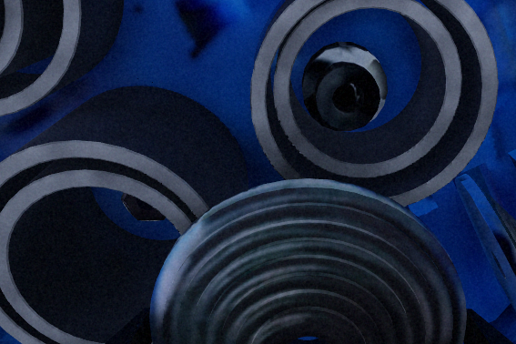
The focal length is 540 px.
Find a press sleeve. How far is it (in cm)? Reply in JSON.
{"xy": [367, 157], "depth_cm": 20.4}
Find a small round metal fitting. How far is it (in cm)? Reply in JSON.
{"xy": [333, 73], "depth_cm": 19.6}
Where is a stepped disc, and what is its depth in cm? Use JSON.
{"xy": [400, 310], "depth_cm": 13.6}
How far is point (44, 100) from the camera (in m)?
0.224
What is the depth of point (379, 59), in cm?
22.2
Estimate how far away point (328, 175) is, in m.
0.216
